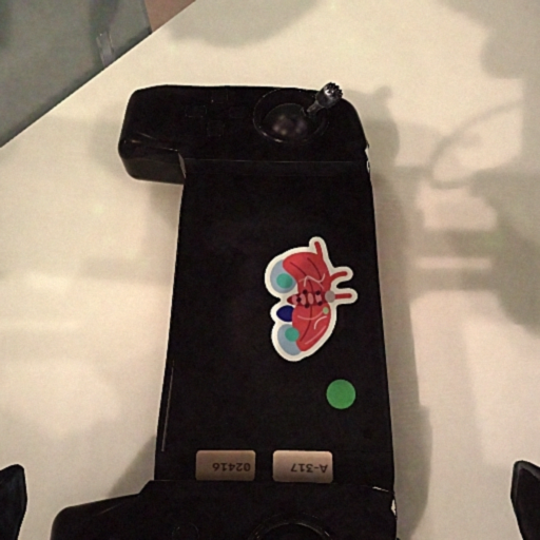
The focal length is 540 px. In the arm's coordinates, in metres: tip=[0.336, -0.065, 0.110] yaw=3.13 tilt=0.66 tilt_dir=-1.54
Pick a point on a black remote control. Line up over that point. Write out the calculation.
Black remote control: pixel (286, 218)
Spot straight below the gripper: (277, 502)
Gap right in the picture ≈ 0.004 m
Gap up in the picture ≈ 0.109 m
Picture right, in the arm's axes = (cos(yaw), sin(yaw)) = (cos(3.13), sin(3.13)) = (-1.000, 0.012)
Picture up, in the arm's axes = (-sin(yaw), cos(yaw)) = (-0.012, -1.000)
Move = gap right × picture right + gap up × picture up = 0.004 × (-1.000, 0.012) + 0.109 × (-0.012, -1.000) = (-0.005, -0.109) m
Goal = tip + move = (0.336, -0.065) + (-0.005, -0.109) = (0.331, -0.174) m
Distance to move = √((-0.005)² + (-0.109)²) = 0.109 m
Lined up before moving (within 0.02 m)? 0.109 ≥ 0.02, so no
